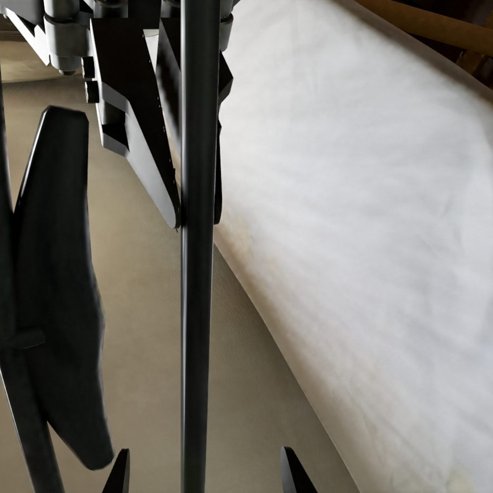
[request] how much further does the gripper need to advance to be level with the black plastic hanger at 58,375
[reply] Close to 13 millimetres.
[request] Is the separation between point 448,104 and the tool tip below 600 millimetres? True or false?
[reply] true
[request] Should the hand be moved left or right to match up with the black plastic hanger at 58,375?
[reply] I'm going with left.
